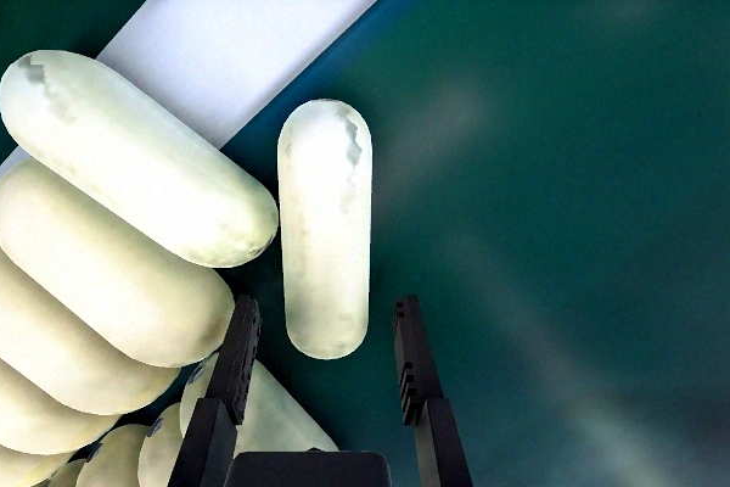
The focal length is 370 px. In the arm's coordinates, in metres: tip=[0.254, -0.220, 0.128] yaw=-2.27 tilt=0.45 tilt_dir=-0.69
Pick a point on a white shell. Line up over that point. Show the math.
White shell: pixel (66, 88)
Going straight down, the gripper lands at: (330, 278)
Offset right in the picture ≈ -0.070 m
Offset up in the picture ≈ 0.073 m
Picture right, in the arm's axes = (cos(yaw), sin(yaw)) = (cos(-2.27), sin(-2.27)) = (-0.644, -0.765)
Picture up, in the arm's axes = (-sin(yaw), cos(yaw)) = (0.765, -0.644)
Move = offset right * picture right + offset up * picture up = -0.070 * (-0.644, -0.765) + 0.073 * (0.765, -0.644) = (0.101, 0.007) m
Target = tip + move = (0.254, -0.220) + (0.101, 0.007) = (0.355, -0.213) m
Distance to move = sqrt(0.101^2 + 0.007^2) = 0.101 m
Lined up to begin with (within 0.02 m)? 0.101 >= 0.02, so no
